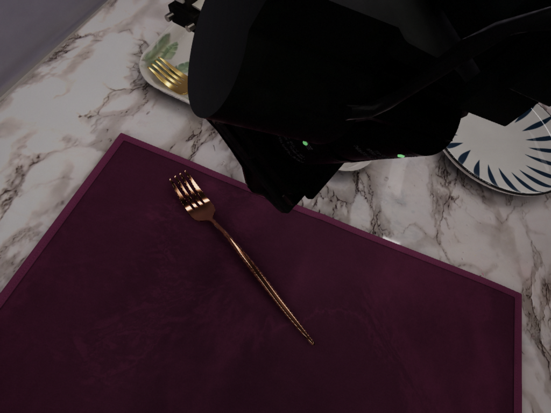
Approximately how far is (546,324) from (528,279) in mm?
50

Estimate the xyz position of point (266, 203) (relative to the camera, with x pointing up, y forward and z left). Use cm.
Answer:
(0.3, 44.3, 1.0)

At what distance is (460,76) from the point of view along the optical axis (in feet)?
0.513

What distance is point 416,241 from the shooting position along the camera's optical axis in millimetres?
461

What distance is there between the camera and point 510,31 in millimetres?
121

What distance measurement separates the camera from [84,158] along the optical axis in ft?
1.408

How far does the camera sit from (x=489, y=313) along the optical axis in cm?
43.0

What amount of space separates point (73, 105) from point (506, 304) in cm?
52.6

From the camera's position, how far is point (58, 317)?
1.137 feet

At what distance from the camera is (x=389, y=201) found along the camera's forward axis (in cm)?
48.1

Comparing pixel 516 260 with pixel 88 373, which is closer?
pixel 88 373

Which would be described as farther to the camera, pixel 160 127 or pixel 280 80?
pixel 160 127

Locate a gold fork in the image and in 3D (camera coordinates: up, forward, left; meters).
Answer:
(182, 91), at (0.139, 0.492, 0.112)

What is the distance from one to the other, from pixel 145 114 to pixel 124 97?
35 mm

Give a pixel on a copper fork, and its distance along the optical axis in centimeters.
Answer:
[204,213], 42.0 centimeters

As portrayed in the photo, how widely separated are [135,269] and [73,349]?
0.269 feet

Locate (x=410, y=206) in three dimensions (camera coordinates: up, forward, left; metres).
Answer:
(0.000, 0.483, -0.160)

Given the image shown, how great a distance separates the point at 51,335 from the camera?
0.339m

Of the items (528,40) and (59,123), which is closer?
(528,40)
